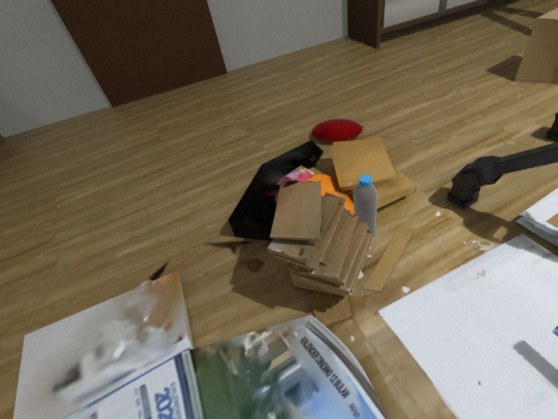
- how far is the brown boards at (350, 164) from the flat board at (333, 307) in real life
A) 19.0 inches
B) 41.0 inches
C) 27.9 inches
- A
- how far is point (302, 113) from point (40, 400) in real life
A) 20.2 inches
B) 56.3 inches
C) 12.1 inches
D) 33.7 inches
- B
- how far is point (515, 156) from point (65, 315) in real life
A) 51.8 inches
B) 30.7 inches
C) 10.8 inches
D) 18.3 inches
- A
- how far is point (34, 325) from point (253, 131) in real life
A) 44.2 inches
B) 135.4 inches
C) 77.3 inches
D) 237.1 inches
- A
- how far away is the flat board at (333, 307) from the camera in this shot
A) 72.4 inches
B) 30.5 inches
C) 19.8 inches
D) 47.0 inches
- B
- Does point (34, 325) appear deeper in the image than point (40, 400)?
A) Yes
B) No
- A
